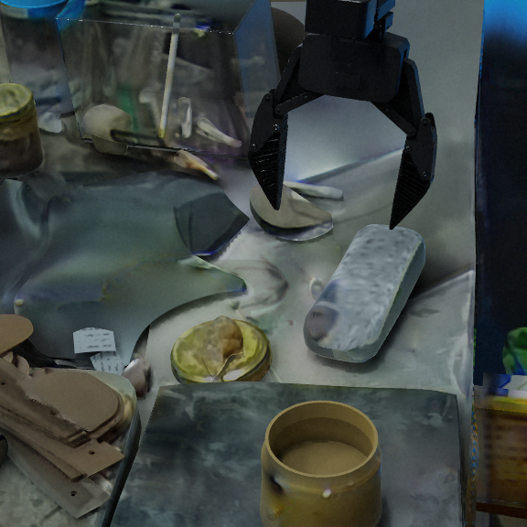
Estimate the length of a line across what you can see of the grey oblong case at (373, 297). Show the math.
Actual size ≈ 6.7 cm
Endpoints: (333, 273), (399, 313)
Apparent size = sqrt((399 - 333)^2 + (313 - 273)^2) = 77 px
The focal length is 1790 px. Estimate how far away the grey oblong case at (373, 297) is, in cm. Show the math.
Depth = focal length * actual size / apparent size = 1790 * 6.7 / 77 = 155.8 cm
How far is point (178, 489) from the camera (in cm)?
132.7
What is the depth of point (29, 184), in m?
1.721
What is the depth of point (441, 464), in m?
1.337
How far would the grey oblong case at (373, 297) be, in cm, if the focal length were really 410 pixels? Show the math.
Depth = focal length * actual size / apparent size = 410 * 6.7 / 77 = 35.7 cm
